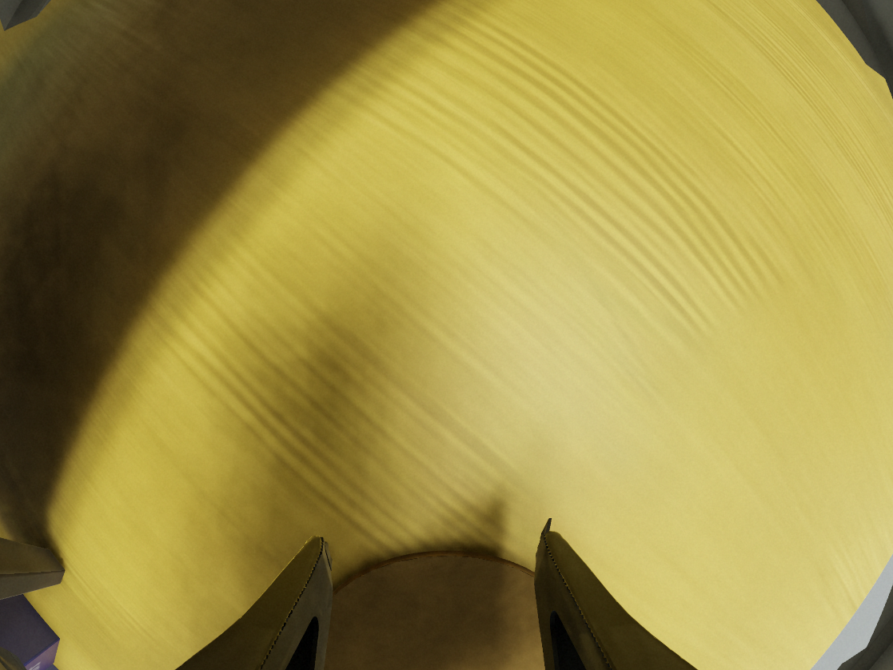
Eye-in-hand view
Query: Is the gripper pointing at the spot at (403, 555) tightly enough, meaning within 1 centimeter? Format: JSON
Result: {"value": false}
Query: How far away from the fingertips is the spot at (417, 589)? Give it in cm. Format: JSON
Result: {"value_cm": 3.7}
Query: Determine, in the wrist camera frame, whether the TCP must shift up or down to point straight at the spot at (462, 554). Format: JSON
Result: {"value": "down"}
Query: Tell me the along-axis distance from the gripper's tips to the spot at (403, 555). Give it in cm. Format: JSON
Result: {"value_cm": 1.8}
